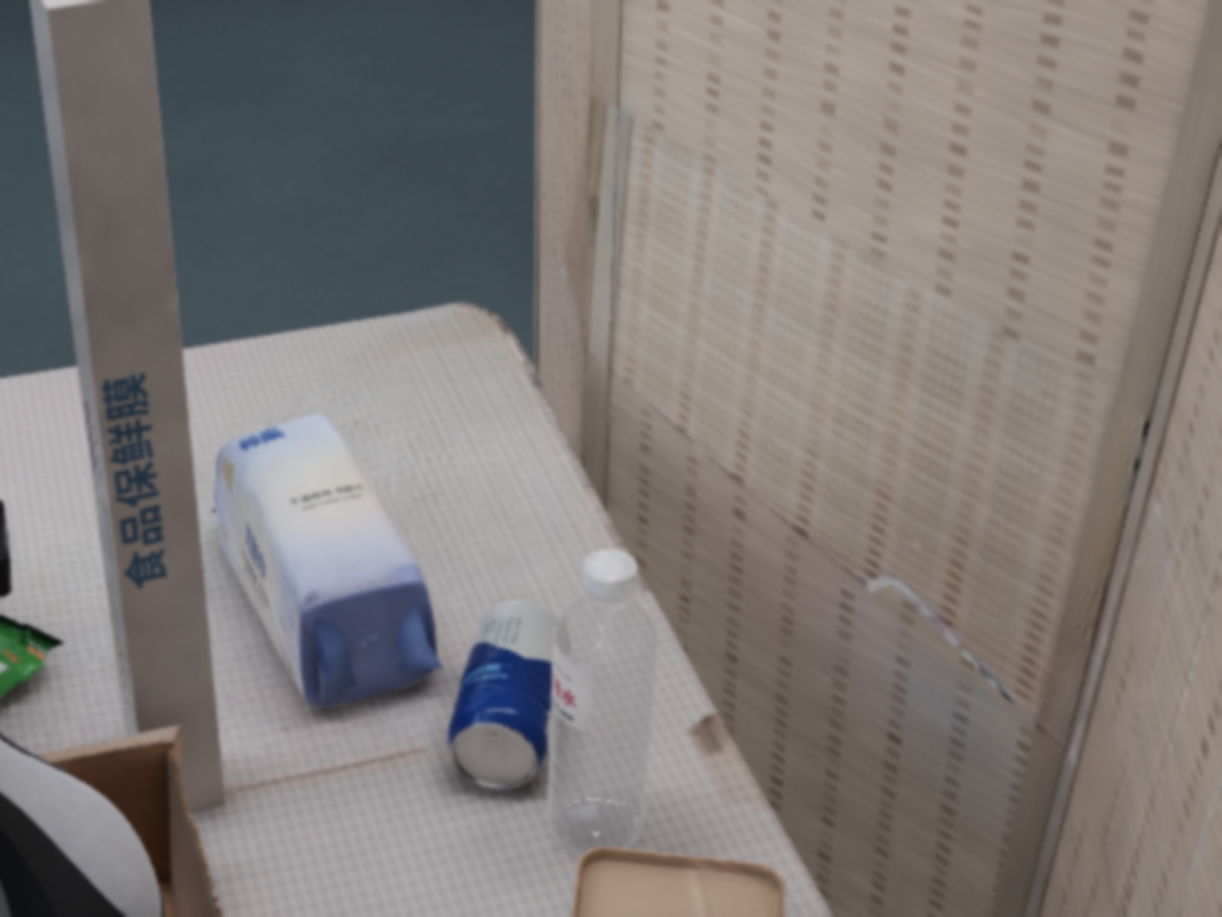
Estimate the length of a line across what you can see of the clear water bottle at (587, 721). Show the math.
Real size ≈ 5.8 cm
Opposite edges: (552, 719), (650, 726)
Size in pixels = sqrt((650 - 552)^2 + (726 - 719)^2) = 98 px
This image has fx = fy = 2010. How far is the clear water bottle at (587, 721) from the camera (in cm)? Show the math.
Distance = focal length * real size / size in pixels = 2010 * 5.8 / 98 = 119.0 cm
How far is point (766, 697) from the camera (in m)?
1.759
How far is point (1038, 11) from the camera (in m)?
1.272
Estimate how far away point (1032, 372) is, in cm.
139.3
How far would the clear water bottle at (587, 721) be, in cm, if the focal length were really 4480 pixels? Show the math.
Distance = focal length * real size / size in pixels = 4480 * 5.8 / 98 = 265.1 cm
